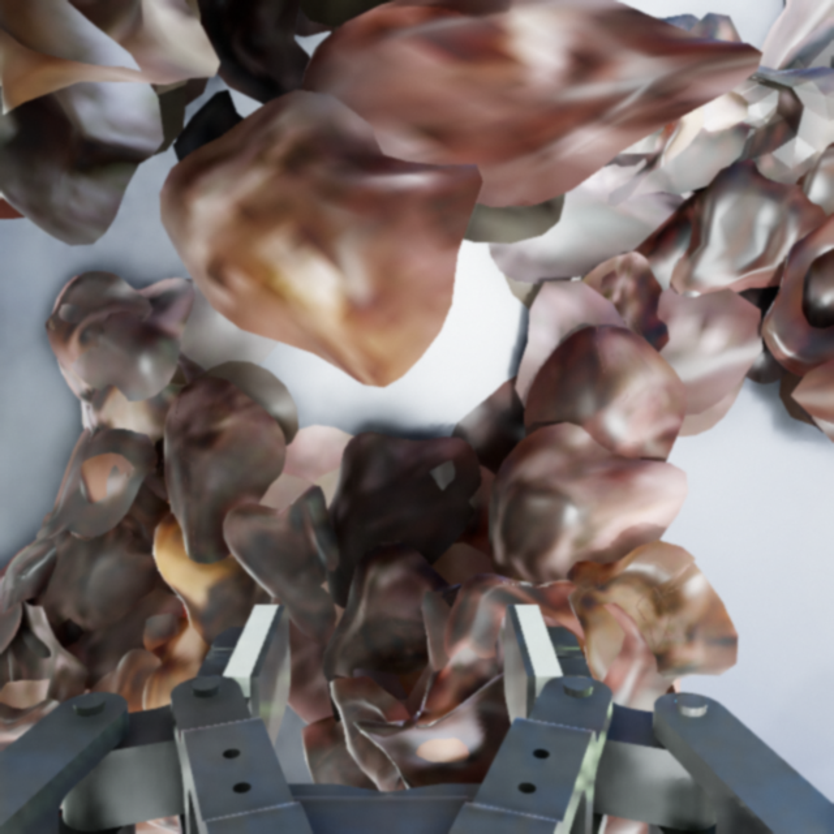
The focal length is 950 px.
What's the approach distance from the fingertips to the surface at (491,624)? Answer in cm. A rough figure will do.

4cm

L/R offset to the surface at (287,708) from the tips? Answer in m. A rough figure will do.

Left 0.04m

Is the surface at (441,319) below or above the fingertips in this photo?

Above

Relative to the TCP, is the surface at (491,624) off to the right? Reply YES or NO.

YES

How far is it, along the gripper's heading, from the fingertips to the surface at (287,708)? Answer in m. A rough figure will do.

0.14m

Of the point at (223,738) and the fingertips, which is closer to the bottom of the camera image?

The point at (223,738)

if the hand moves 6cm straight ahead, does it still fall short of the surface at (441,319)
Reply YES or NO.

NO

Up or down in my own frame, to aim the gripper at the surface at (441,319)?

Up

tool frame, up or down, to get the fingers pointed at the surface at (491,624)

Down

